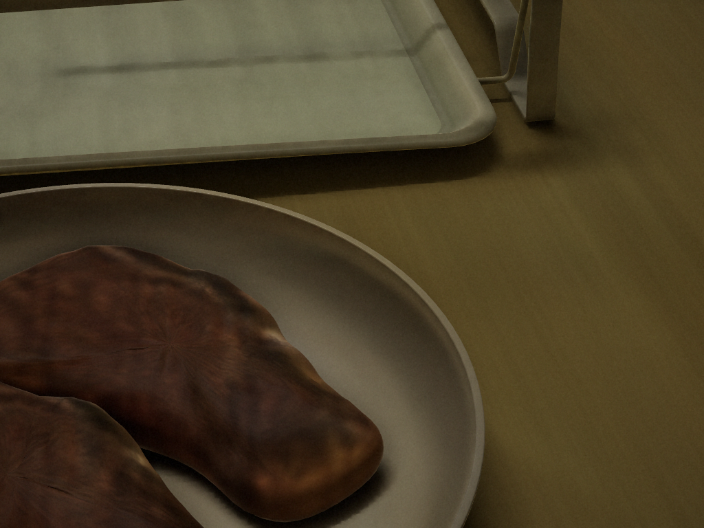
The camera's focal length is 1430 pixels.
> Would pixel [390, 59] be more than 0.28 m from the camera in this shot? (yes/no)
Yes
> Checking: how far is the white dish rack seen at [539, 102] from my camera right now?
From the viewpoint of this photo, the white dish rack seen at [539, 102] is 0.558 m away.
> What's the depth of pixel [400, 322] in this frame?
Along the camera's viewing axis, pixel [400, 322] is 0.422 m out.
